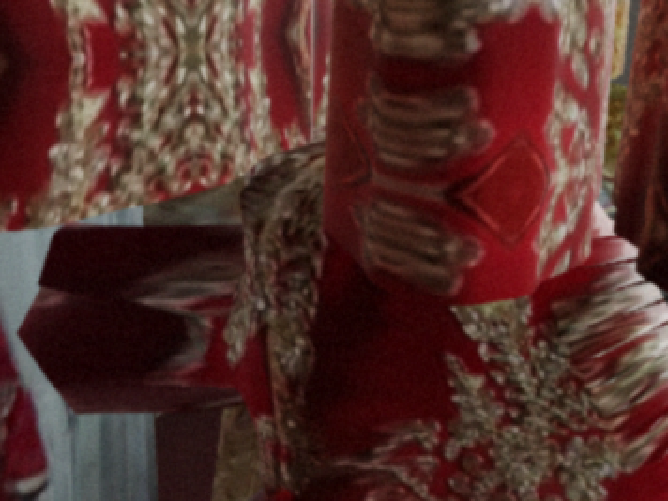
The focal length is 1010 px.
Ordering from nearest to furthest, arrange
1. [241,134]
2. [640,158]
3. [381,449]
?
[241,134] < [640,158] < [381,449]

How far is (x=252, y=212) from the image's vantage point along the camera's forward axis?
610 mm

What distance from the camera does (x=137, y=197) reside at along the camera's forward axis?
15.48 inches

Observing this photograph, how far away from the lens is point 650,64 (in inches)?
20.36

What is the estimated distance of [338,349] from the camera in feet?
1.99

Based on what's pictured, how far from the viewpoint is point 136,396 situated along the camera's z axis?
0.75 metres

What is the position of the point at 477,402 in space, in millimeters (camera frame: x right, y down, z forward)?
(88, 93, 616)

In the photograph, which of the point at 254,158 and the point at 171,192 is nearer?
the point at 171,192

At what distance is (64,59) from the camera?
13.87 inches

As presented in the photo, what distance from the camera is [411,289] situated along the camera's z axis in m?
0.35

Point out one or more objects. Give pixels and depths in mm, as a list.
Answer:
- hanging gown [430,29]: 327 mm

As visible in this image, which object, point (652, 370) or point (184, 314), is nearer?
point (652, 370)

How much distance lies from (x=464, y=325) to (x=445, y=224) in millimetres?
267

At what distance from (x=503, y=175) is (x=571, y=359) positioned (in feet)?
0.85

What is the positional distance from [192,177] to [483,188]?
0.439 ft

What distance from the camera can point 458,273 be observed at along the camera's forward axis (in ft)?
1.13

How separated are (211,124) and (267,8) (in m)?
0.09

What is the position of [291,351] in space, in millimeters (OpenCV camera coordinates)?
(-26, 63, 625)
